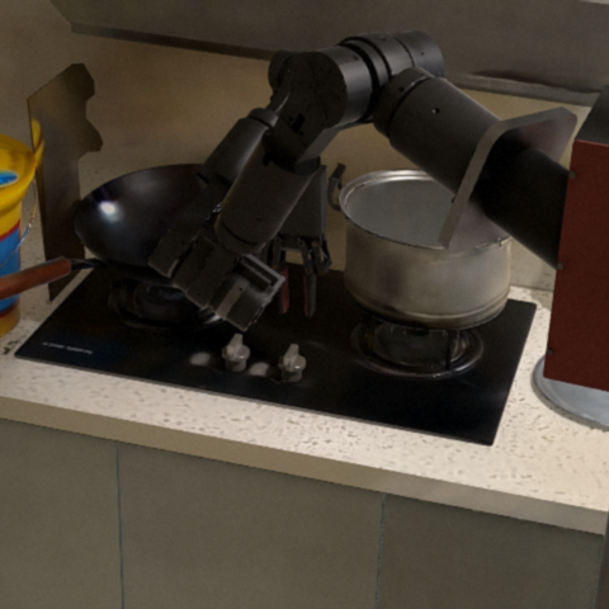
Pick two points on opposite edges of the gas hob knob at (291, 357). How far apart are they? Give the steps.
Actual span ≈ 5.6 cm
Edges: (291, 344), (291, 381)
Span in the image = 381 − 344 = 37 px
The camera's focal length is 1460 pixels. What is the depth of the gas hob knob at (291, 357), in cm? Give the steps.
Depth = focal length × actual span / span in the image = 1460 × 5.6 / 37 = 221.0 cm
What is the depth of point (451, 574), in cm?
207.5
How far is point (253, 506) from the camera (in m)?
2.109
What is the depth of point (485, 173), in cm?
146.5
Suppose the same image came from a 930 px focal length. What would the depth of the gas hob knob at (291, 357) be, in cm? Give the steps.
Depth = focal length × actual span / span in the image = 930 × 5.6 / 37 = 140.8 cm
